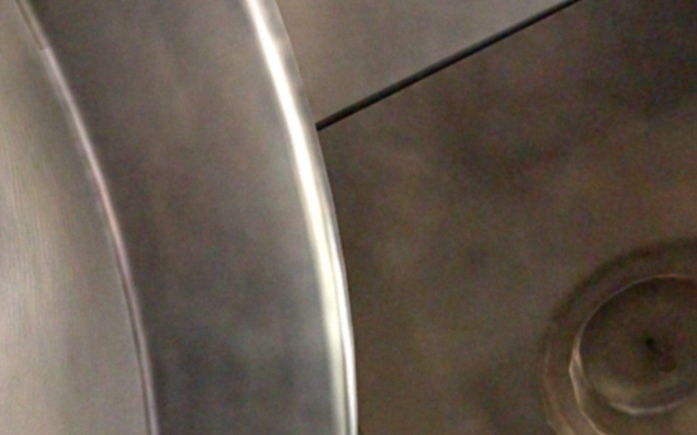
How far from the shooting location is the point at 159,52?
96 mm

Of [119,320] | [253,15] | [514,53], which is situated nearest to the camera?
[253,15]

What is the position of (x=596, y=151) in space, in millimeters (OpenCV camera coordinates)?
(100, -27, 403)

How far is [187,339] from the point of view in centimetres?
10.5

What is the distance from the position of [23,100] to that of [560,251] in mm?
283

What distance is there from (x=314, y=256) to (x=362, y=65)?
11.0cm

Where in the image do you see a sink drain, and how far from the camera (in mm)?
(684, 362), 464 mm

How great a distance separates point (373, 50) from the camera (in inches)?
8.11

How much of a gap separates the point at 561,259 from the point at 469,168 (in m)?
0.057

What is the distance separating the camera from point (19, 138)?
0.608 ft

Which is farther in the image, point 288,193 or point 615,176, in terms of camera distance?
point 615,176

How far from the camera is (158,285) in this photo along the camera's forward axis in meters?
0.104

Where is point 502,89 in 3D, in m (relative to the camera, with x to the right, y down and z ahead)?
(0.061, -0.051, 0.393)

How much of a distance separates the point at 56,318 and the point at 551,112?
0.256m

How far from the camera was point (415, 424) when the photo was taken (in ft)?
1.424

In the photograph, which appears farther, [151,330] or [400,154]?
[400,154]

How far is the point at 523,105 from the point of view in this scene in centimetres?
39.5

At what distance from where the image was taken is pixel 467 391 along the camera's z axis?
1.417 ft
